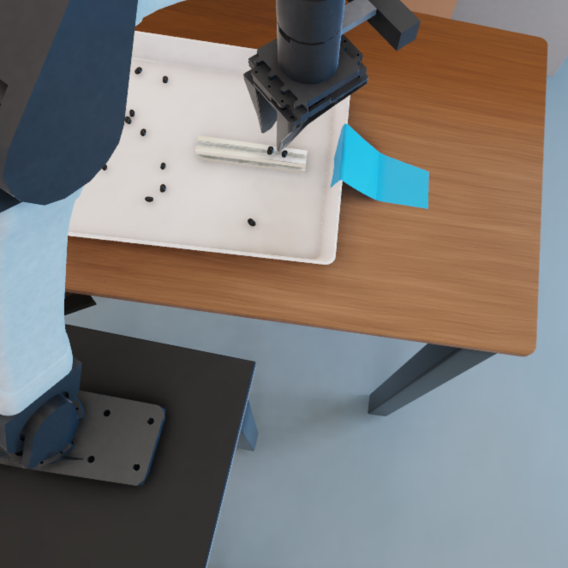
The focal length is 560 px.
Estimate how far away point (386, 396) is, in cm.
105.9
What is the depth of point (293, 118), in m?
0.531
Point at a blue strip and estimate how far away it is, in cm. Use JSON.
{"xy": [349, 152], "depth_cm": 63.5}
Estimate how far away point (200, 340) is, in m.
1.279
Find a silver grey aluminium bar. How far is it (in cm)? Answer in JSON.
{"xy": [234, 154], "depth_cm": 62.0}
